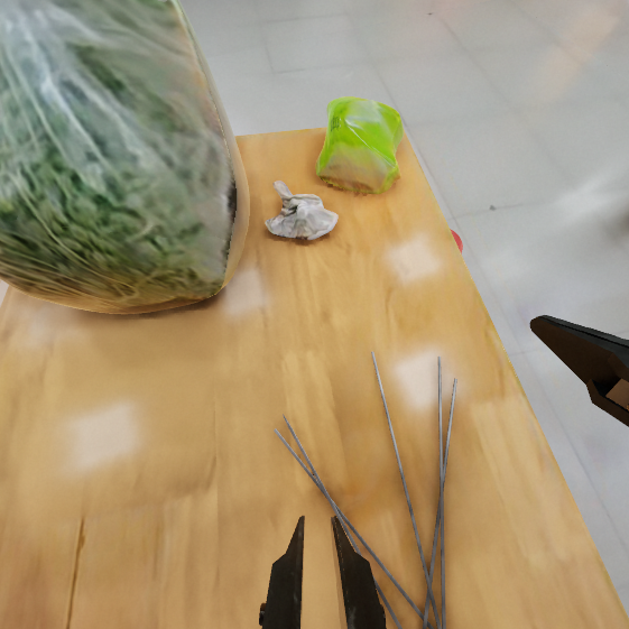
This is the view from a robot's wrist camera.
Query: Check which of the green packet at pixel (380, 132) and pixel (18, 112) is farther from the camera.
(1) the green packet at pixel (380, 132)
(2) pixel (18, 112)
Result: (1)
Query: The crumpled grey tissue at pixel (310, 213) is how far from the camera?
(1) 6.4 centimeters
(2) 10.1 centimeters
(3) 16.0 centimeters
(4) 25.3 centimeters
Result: (4)
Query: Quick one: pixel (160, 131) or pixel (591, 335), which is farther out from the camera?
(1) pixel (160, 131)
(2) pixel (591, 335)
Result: (1)
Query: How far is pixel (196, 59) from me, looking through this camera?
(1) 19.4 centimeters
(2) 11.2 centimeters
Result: (1)
